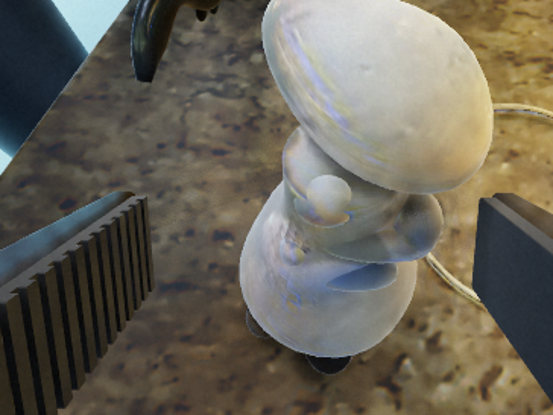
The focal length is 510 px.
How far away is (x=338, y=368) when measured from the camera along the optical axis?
0.648 feet

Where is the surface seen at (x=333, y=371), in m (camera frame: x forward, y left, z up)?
(0.198, -0.023, -0.064)

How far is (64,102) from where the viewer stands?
26.7cm

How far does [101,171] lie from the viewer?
0.25 m

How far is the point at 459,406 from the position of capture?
19.9 centimetres

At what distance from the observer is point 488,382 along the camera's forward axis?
0.20 metres

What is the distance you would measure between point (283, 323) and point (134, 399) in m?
0.09

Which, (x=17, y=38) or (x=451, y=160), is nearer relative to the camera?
(x=451, y=160)

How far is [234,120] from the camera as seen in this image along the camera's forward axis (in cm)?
25.5

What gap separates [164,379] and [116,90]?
147 mm

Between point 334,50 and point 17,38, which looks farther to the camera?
point 17,38

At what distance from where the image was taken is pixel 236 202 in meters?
0.24

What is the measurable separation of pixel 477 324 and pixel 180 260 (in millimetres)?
133

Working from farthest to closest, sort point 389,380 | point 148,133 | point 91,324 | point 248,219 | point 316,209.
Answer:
1. point 148,133
2. point 248,219
3. point 389,380
4. point 316,209
5. point 91,324

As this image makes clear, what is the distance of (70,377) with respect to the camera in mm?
76

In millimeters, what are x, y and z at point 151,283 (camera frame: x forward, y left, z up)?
(108, 26, -16)

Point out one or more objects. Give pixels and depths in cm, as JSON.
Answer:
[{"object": "black toy dragon", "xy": [151, 22], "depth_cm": 17.9}]

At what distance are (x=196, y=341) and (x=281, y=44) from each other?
0.15 metres
